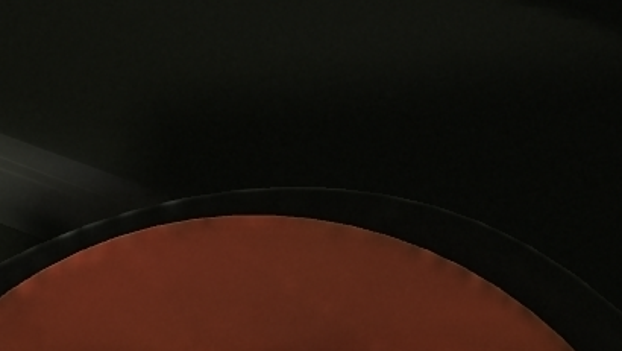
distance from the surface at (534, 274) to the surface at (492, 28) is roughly 10.4 cm
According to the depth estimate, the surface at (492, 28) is 23.3 cm from the camera.
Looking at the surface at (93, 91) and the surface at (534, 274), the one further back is the surface at (93, 91).
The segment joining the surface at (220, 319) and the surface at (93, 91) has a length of 17.1 cm.
